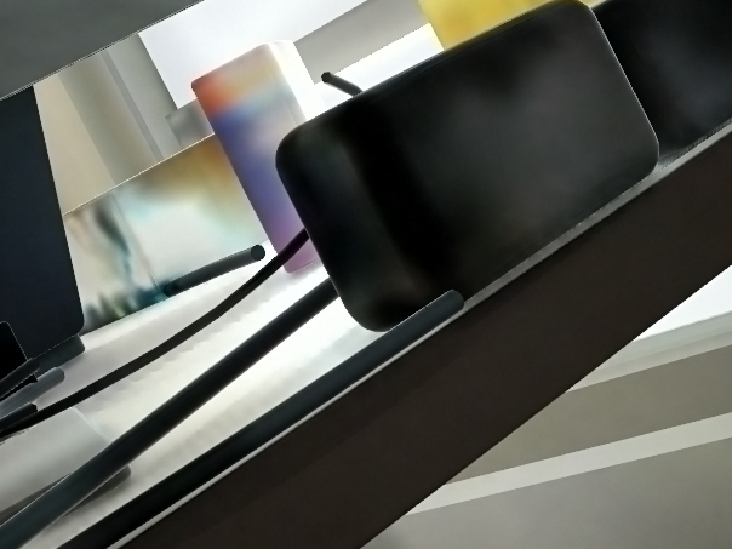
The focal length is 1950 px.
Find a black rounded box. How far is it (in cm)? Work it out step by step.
Position in the image: (402, 148)
Opposite edges: (419, 61), (521, 262)
Apparent size = √((521 − 419)² + (262 − 61)²) = 225 px
True size ≈ 5.0 cm
Depth = focal length × true size / apparent size = 1950 × 5.0 / 225 = 43.3 cm
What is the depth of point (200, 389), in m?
0.441
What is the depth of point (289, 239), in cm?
75.2
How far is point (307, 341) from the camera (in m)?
0.516
